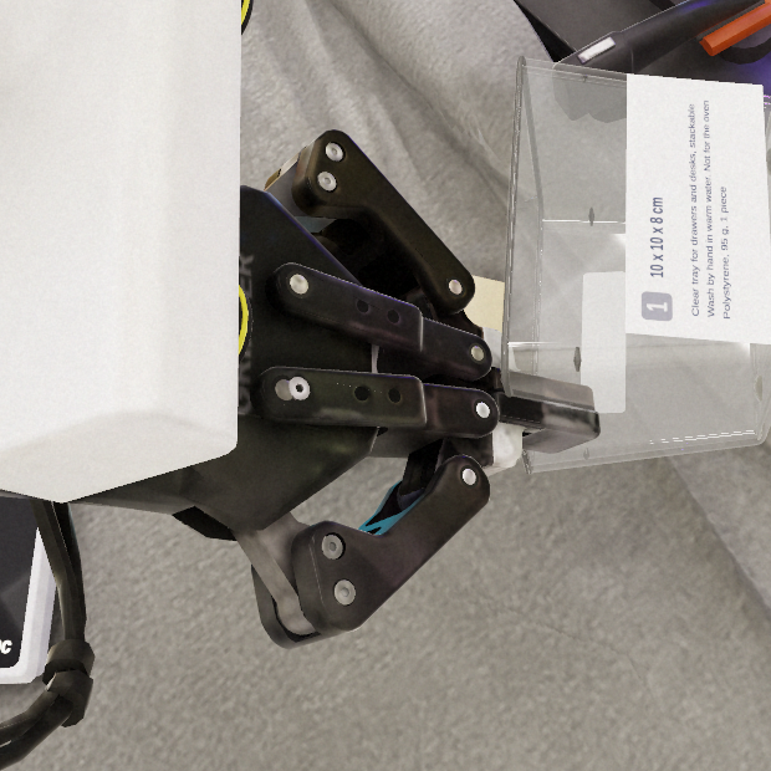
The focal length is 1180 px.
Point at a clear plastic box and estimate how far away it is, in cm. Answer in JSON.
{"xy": [657, 231], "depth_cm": 31.2}
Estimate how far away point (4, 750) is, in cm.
25.4
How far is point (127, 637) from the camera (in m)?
0.46
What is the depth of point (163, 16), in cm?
17.0
